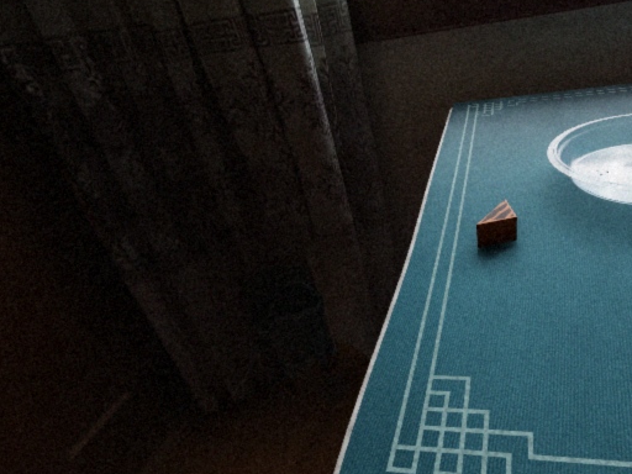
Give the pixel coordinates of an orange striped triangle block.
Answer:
(501,222)

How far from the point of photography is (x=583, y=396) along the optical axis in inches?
9.09

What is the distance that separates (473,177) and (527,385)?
0.362m

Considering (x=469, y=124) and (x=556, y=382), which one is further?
(x=469, y=124)

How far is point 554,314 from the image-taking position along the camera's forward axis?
11.89 inches

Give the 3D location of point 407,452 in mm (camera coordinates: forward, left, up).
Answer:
(242, -61, -137)

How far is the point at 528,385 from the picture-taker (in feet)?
0.829

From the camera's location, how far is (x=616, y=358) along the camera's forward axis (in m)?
0.247

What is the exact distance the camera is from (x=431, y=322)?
339mm

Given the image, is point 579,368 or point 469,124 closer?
point 579,368

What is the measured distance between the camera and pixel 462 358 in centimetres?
29.4

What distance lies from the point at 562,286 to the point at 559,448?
0.162 metres

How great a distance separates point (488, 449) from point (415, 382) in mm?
77

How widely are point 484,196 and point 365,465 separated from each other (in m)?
0.372

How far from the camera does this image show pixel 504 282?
355mm

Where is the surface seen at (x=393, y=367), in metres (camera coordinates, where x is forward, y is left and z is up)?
(0.309, -0.064, -0.101)

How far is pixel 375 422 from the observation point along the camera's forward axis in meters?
0.270
